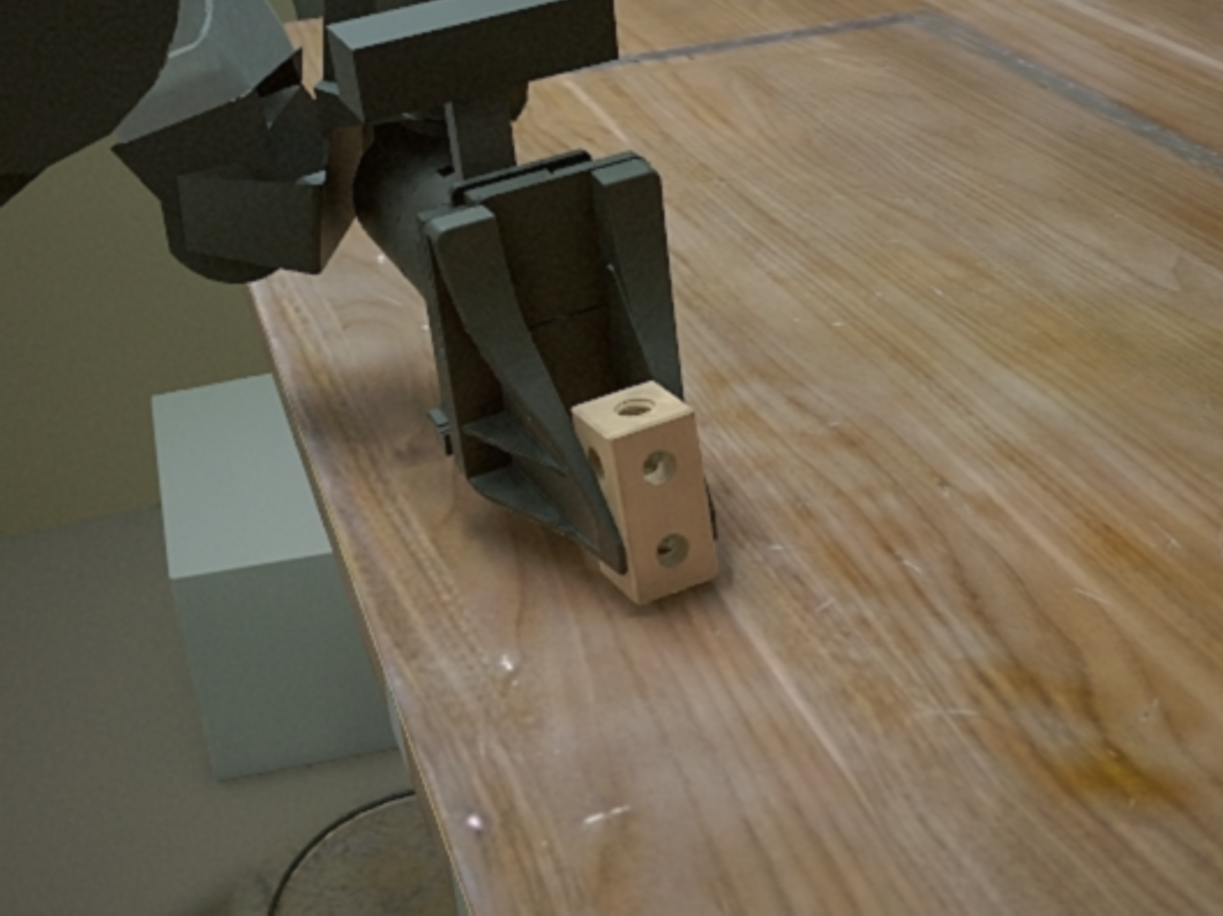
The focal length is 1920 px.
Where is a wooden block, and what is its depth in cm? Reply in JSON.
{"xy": [628, 432], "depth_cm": 58.8}
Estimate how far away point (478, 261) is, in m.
0.605
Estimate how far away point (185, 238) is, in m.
0.699
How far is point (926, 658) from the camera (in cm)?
57.9
